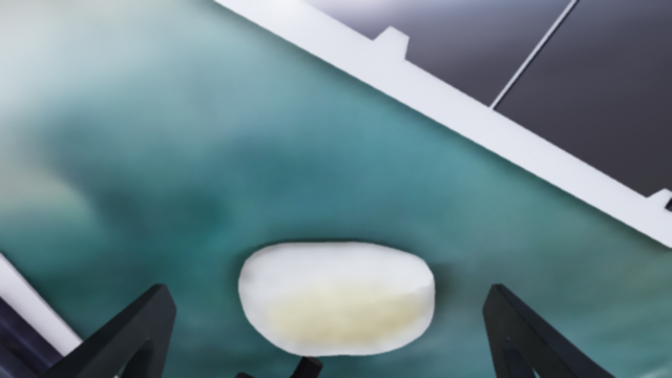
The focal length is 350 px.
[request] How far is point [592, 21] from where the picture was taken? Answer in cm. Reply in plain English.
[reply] Relative to the camera, point [592, 21] sits at a depth of 7.9 centimetres.
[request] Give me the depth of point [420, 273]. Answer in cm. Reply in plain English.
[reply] The camera sees point [420, 273] at a depth of 11.1 centimetres.
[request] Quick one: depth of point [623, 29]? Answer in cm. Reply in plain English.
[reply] The range from the camera to point [623, 29] is 8.0 centimetres.
